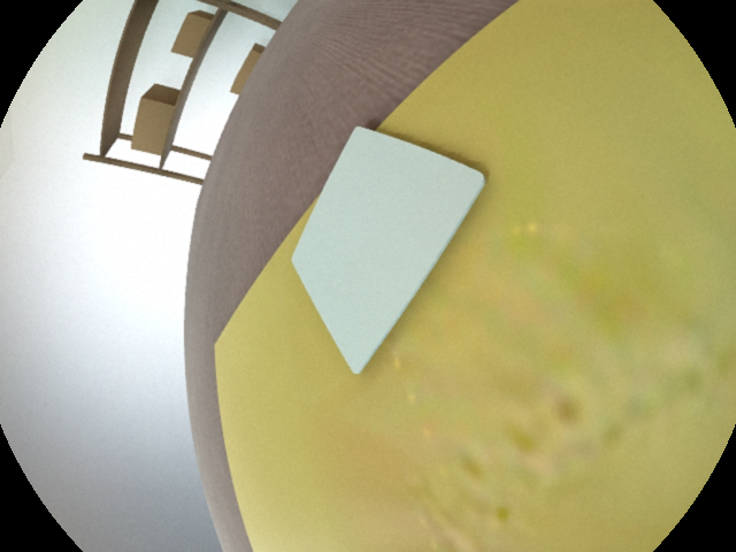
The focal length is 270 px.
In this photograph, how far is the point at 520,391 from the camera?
0.136 ft

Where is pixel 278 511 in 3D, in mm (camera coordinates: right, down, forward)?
(-49, 129, 105)

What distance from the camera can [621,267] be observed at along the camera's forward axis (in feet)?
0.10

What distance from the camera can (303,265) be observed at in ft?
0.34

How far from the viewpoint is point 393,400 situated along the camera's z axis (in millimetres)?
63

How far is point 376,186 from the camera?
0.250 feet

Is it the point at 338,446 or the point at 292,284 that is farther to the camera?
the point at 292,284

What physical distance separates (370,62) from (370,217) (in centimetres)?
8.6

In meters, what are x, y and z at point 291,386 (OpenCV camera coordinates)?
(-0.031, 0.045, 0.103)

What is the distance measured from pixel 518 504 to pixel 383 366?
0.155 ft

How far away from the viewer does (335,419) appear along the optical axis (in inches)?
3.12

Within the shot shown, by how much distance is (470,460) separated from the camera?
45 mm

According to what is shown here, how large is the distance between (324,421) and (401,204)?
73 mm

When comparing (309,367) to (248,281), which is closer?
(309,367)

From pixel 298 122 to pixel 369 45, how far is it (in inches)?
2.68

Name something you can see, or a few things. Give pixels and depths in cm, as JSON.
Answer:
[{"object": "pale offcut", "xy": [404, 211], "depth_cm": 6.7}]

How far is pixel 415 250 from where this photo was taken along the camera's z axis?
0.06m

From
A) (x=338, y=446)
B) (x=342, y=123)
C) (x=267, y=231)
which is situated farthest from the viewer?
(x=267, y=231)
